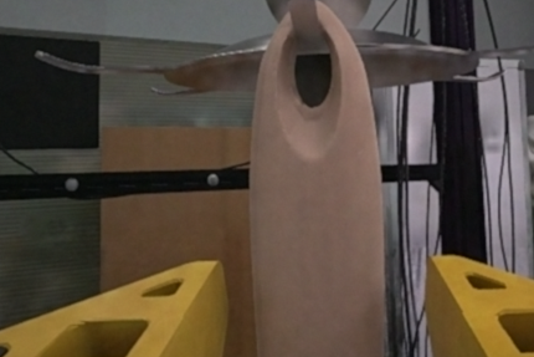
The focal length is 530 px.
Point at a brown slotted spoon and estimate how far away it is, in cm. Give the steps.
Position in the image: (324, 152)
Edge pixels: (249, 206), (382, 206)
Span in the image = 382 - 249 = 133 px
True span ~ 2.3 cm
Distance = focal length * true span / span in the image = 530 * 2.3 / 133 = 9.2 cm
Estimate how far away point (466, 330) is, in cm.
7.1
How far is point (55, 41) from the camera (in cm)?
171.1
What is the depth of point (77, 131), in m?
1.717
